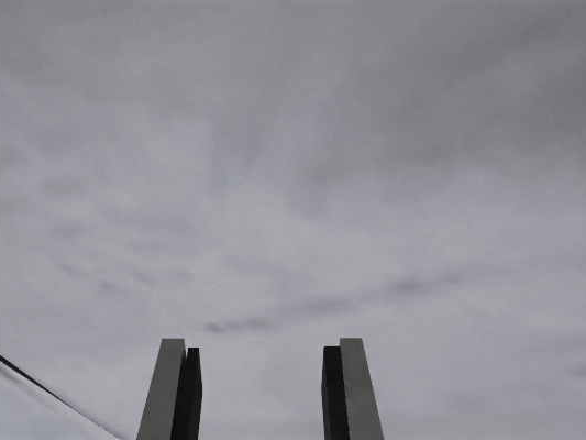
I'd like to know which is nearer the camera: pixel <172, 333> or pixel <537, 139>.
pixel <537, 139>
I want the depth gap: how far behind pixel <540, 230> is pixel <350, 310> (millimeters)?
33mm
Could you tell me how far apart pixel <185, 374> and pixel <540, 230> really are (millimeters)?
83mm
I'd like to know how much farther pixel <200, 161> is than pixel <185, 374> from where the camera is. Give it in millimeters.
28mm
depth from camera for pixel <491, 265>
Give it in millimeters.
167mm
